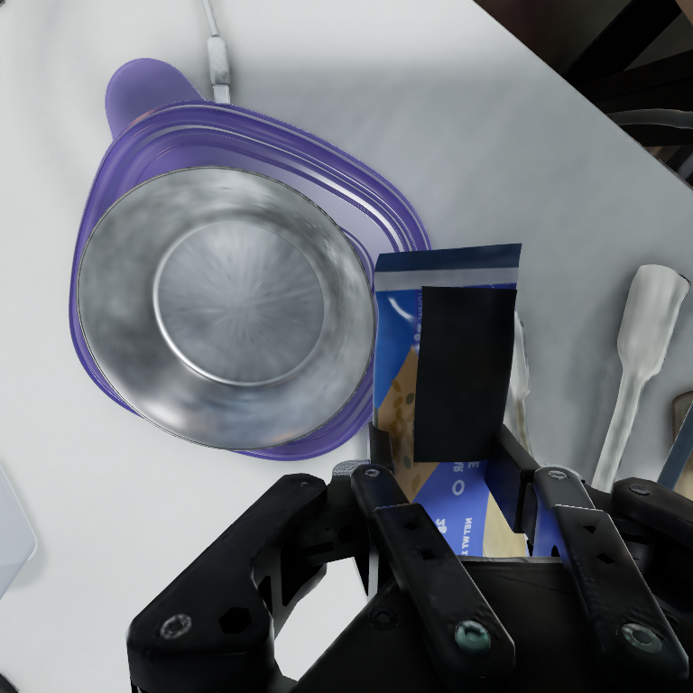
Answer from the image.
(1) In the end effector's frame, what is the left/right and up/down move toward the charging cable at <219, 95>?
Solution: left by 8.8 centimetres and up by 13.6 centimetres
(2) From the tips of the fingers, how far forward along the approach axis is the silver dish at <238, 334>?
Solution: about 6.6 centimetres
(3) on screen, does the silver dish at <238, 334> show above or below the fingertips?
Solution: above
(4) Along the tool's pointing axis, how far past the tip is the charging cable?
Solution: about 5.0 centimetres
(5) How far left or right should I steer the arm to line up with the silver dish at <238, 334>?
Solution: left by 9.0 centimetres
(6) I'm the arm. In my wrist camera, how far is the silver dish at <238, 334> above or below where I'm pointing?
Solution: up by 2.9 centimetres
